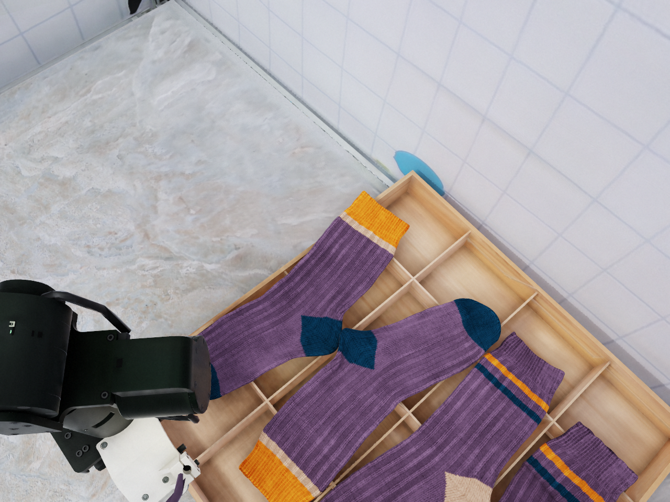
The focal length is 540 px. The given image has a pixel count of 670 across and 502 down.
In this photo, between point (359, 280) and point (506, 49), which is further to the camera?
point (359, 280)

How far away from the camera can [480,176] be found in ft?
2.114

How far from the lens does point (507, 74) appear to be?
51.8 centimetres

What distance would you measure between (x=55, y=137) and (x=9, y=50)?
189 millimetres

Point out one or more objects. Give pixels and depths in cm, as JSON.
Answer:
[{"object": "purple sock", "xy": [301, 295], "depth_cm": 62.5}]

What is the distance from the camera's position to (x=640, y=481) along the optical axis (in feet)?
1.915

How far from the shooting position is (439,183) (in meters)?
0.714

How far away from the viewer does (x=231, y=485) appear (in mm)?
575

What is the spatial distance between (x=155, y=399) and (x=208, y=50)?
0.646 metres

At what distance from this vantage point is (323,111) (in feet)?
2.683

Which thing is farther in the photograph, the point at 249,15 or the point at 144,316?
the point at 249,15

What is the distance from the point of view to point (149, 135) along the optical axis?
775 mm

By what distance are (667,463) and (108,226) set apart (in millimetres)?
714

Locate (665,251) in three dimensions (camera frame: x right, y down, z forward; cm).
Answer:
(31.5, 0.1, 51.2)

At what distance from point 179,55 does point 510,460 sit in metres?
0.738

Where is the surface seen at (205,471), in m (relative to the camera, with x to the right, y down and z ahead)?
(-0.140, 0.238, 0.579)

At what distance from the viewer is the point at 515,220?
0.647 metres
